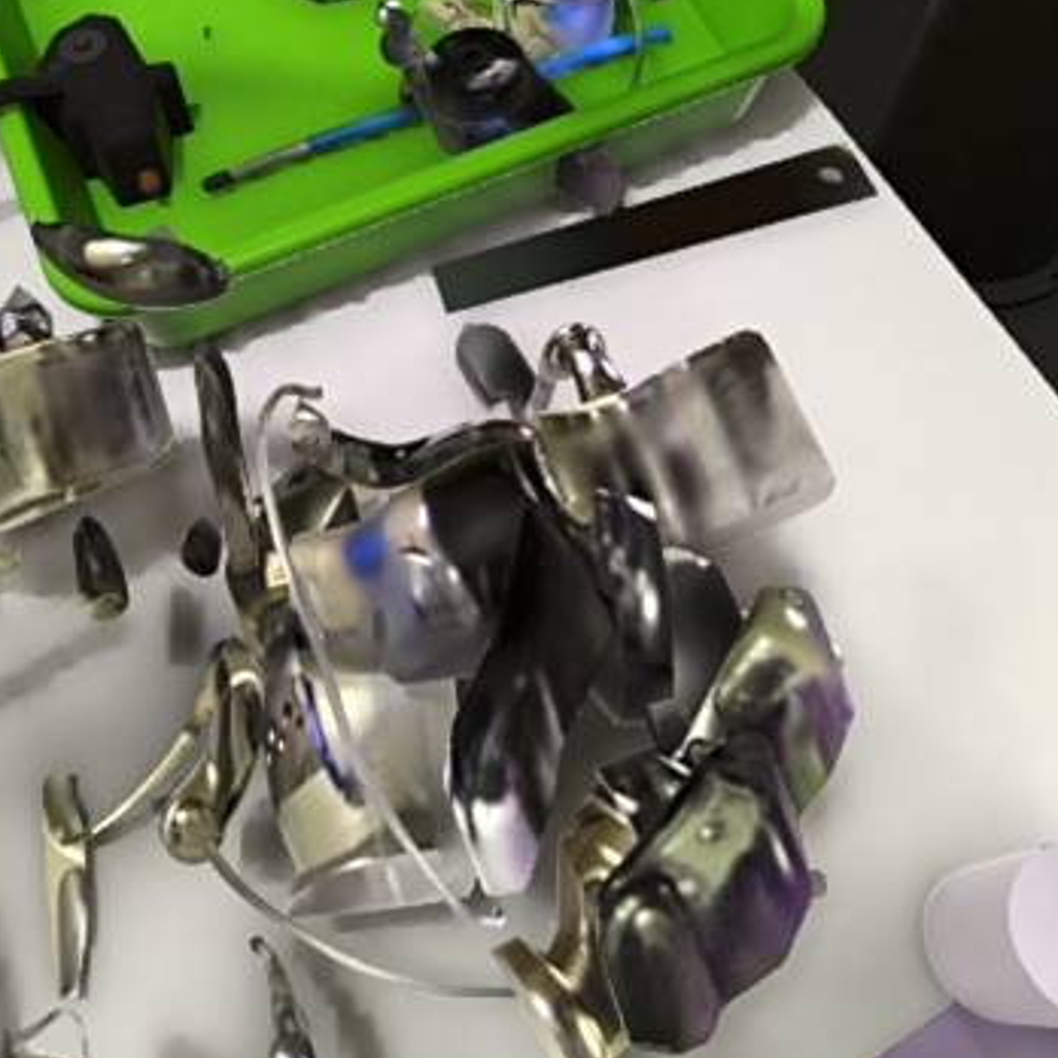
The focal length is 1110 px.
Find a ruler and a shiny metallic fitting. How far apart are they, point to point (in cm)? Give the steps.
Ruler: at (576, 244), depth ≈ 40.2 cm
Shiny metallic fitting: at (728, 901), depth ≈ 20.2 cm
Offset across the image ≈ 15.2 cm
Depth offset = 40.2 − 20.2 = 20.0 cm
Straight-line distance = √(offset across the image² + depth offset²) = √(15.2² + 20.0²) = 25.1 cm
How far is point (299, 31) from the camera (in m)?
0.450
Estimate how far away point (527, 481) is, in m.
0.248
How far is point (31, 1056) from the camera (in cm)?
22.6
